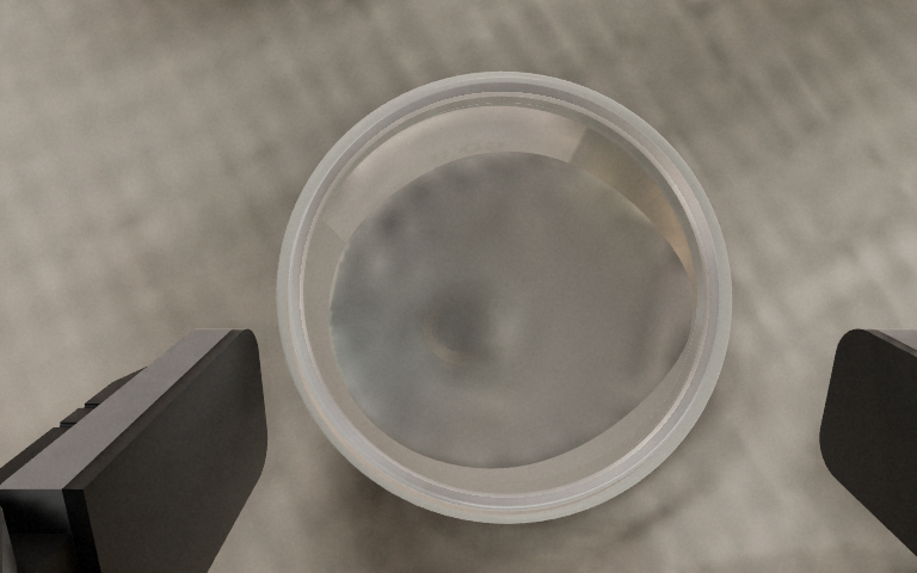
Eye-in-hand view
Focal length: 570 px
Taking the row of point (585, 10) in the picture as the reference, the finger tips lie below it.
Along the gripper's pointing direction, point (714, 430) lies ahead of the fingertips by 19 millimeters.
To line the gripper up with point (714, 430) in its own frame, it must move 20 millimeters down.
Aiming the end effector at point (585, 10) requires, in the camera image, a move up.
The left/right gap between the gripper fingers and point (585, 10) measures 15 millimeters to the right.
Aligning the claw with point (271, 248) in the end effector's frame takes 50 millimeters to the left and 12 millimeters up.
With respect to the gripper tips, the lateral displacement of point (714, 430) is 37 millimeters to the right.
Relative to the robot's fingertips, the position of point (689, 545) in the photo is lower.
